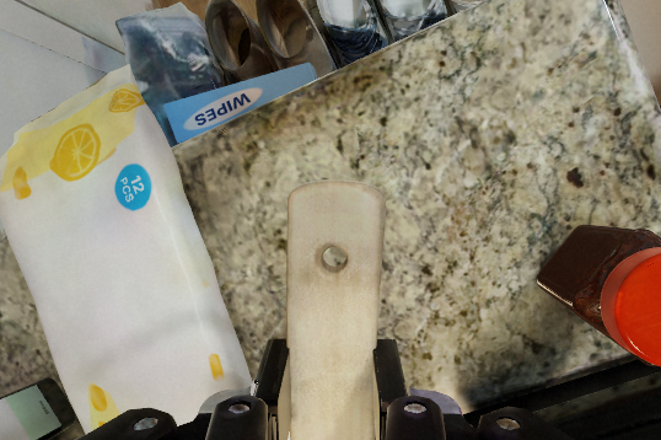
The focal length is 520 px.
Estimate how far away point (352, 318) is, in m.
0.14
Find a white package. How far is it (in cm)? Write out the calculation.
Pixel: (108, 347)
Opposite edges: (30, 291), (197, 228)
Size in the image = √((197 - 30)² + (291 - 228)²) = 178 px
Real size ≈ 13.8 cm
Depth = focal length × real size / size in the image = 520 × 13.8 / 178 = 40.3 cm
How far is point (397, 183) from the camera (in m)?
0.40
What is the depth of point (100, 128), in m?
0.39
